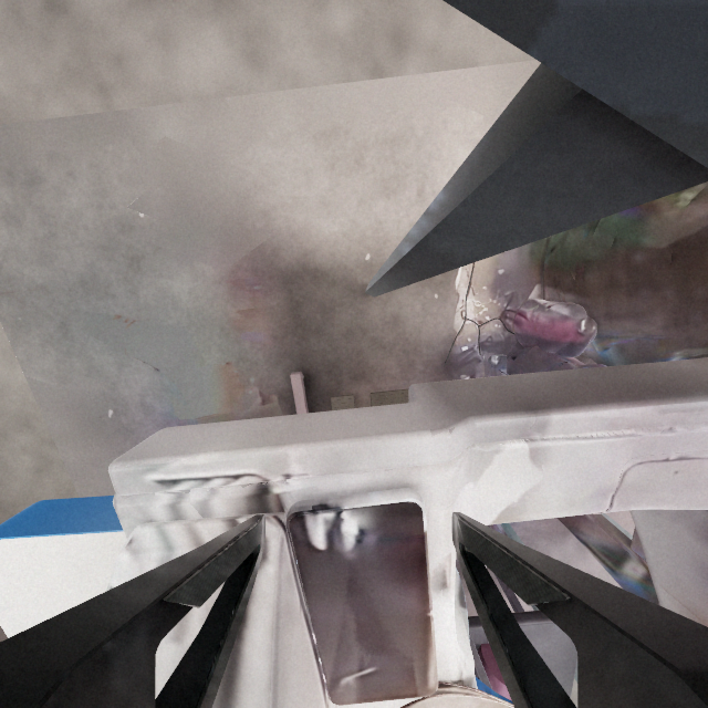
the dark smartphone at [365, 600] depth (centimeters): 12.9
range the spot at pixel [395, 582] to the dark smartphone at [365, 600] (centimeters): 2.2
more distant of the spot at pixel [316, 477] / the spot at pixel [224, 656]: spot at pixel [316, 477]
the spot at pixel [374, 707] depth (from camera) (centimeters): 16.6
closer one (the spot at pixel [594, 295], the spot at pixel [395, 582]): spot at pixel [395, 582]
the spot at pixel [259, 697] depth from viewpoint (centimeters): 9.0
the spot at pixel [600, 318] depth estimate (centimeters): 66.4
